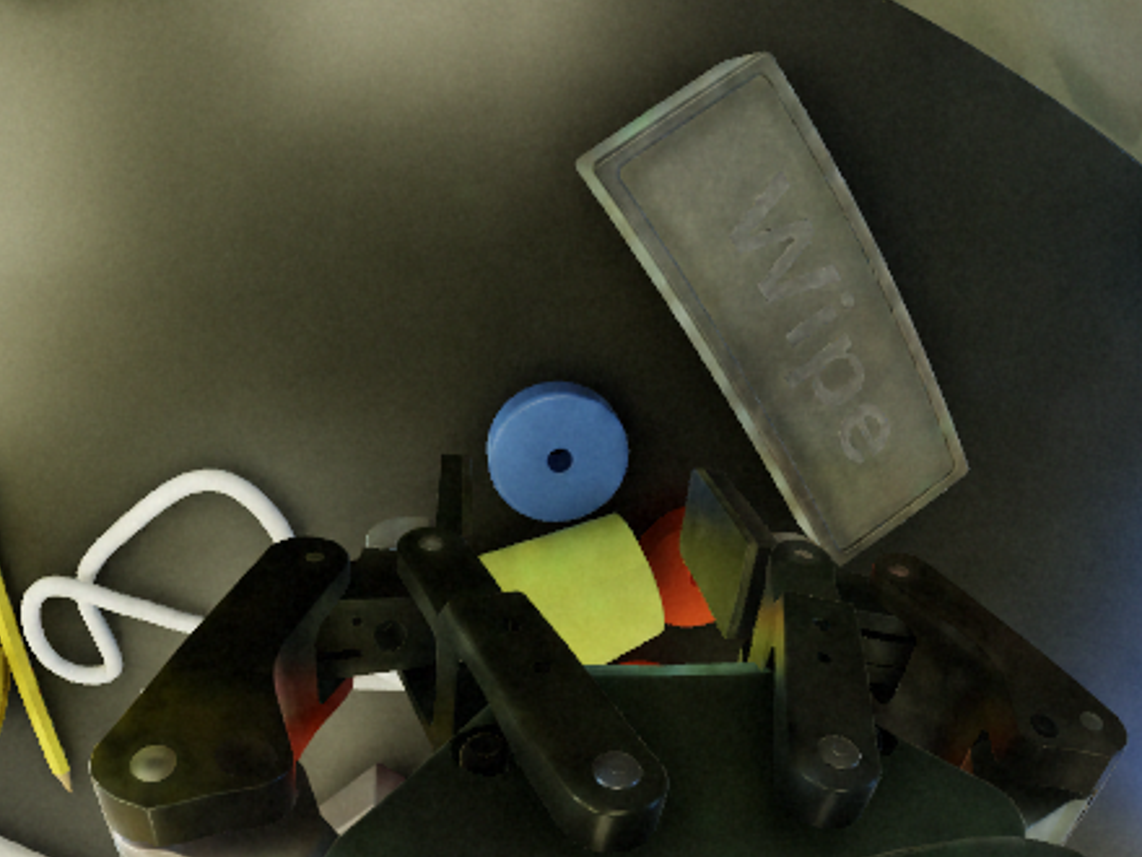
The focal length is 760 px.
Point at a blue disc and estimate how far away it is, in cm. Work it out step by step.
Location: (548, 479)
Opposite edges: (488, 451), (628, 451)
Size in the image = 628 - 488 = 140 px
Real size ~ 3.6 cm
Depth = focal length * real size / size in the image = 760 * 3.6 / 140 = 19.5 cm
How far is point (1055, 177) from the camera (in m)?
0.173
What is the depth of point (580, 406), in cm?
18.7
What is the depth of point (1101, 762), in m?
0.072
